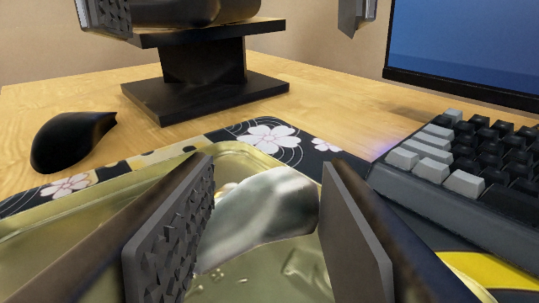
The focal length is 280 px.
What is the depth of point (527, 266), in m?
0.17
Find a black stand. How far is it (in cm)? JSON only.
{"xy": [206, 86], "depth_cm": 46.9}
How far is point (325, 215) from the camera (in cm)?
7.9
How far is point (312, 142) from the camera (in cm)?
32.0
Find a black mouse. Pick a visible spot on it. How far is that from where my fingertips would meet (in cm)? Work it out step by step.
Where the fingertips would meet: pixel (267, 194), depth: about 9.0 cm
Black mouse: pixel (54, 153), depth: about 27.9 cm
Forward = object depth - fingertip depth = 27.9 - 9.0 = 18.9 cm
Right of the fingertips: about -21.3 cm
Down from the fingertips: about -1.2 cm
Total distance = sqrt(forward^2 + right^2 + down^2) = sqrt(18.9^2 + (-21.3)^2 + (-1.2)^2) = 28.5 cm
